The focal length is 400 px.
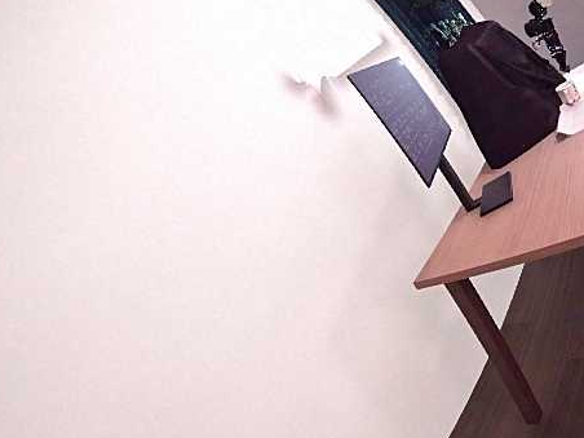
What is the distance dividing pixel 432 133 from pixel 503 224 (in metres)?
0.36

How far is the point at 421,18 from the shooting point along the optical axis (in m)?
2.10

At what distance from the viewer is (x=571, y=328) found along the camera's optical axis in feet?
4.23

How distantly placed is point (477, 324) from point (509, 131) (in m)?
0.67

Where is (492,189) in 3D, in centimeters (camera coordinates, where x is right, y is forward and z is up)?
(62.6, 112.3, 9.1)

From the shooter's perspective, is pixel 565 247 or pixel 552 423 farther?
pixel 552 423

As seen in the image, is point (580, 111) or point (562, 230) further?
point (580, 111)

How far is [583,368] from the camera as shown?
108.6 cm

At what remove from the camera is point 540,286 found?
5.476 feet

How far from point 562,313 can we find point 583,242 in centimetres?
103.9

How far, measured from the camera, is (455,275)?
0.91m

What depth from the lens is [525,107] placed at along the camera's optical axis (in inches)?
46.03

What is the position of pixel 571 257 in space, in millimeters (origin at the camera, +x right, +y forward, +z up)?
(1408, 1641, -196)

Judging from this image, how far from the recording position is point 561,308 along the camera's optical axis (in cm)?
143.4

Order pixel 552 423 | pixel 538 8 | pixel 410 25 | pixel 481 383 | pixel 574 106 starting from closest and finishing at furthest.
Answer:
pixel 552 423, pixel 538 8, pixel 574 106, pixel 481 383, pixel 410 25

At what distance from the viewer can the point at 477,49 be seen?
4.059 feet

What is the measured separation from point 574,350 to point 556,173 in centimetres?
77.4
